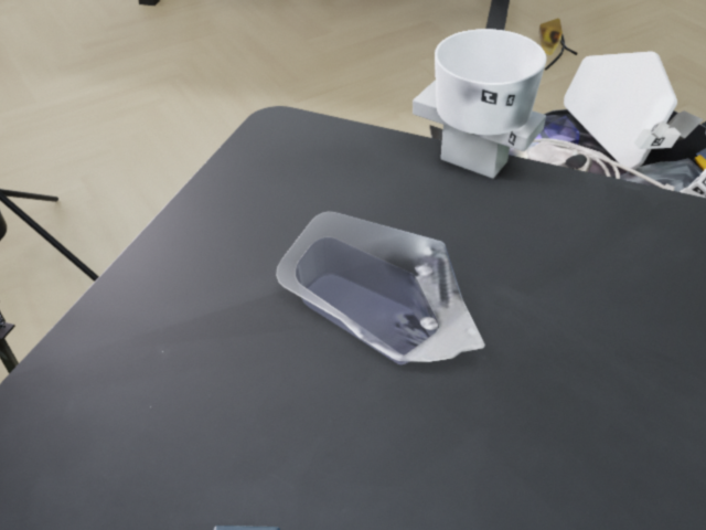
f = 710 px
So how far is the point at [397, 496] from the white round holder at [483, 103]? (in centimeters) Just the number.
Answer:
42.3
Find the distance between the white round holder at [483, 103] and the camera. (in centimeters) Just the number.
Answer:
76.3
What distance separates the white block at [495, 158] from the camera? (in centimeters) Just the number.
Answer:
84.2
How much distance separates the camera from the point at [677, 179]? (in centimeters) Just the number.
Answer:
120.4
Distance of the white block at [495, 158] relative to the point at [481, 357]? (in centimeters) Just the number.
Answer:
27.9
the point at [654, 109] vs the point at [481, 357], which is further away
Answer:
point at [654, 109]
Could you work out the distance between the point at [608, 165] and the point at [381, 170]? (in centimeters) Just the number.
Answer:
57.7
Are the camera and the point at [388, 367] separated by more than 37 centimeters? (Y/N)
Answer:
Y
